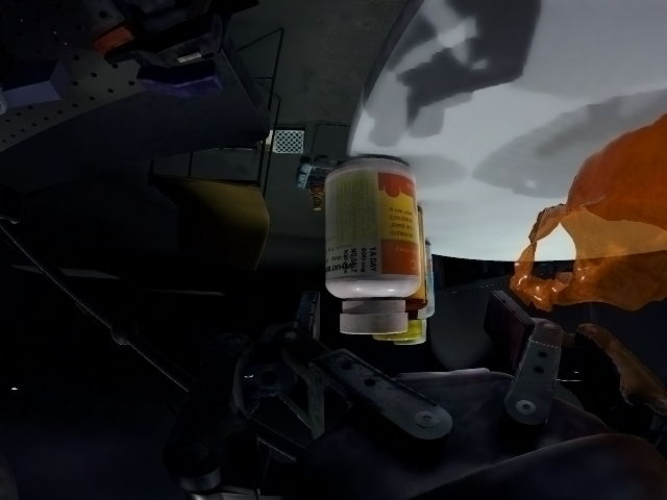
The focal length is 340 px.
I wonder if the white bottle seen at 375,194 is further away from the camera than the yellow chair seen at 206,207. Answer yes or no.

no

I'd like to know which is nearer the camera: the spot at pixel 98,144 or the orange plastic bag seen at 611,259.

the orange plastic bag seen at 611,259

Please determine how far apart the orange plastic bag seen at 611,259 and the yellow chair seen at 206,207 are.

~141.9 cm

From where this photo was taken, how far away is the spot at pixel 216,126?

~33.2 cm

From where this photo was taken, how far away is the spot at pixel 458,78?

~11.1 cm

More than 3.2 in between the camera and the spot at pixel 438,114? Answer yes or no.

yes

